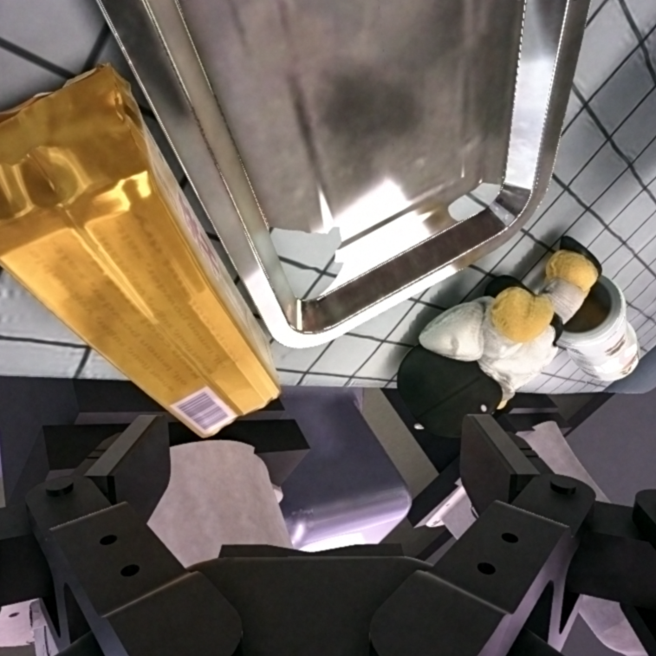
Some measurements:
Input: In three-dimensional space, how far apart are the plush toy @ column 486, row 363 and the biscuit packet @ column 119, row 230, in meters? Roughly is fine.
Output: About 0.26 m.
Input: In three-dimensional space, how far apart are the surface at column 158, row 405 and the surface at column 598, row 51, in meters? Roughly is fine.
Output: About 0.31 m.
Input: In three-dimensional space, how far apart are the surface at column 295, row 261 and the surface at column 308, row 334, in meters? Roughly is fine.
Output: About 0.04 m.
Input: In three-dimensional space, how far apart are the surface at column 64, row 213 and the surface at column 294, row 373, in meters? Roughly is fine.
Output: About 0.20 m.
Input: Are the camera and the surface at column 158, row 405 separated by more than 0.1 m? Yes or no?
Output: Yes.
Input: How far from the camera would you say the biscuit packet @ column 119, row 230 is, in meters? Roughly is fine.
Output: About 0.15 m.
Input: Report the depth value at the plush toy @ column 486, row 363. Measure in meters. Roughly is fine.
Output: About 0.34 m.
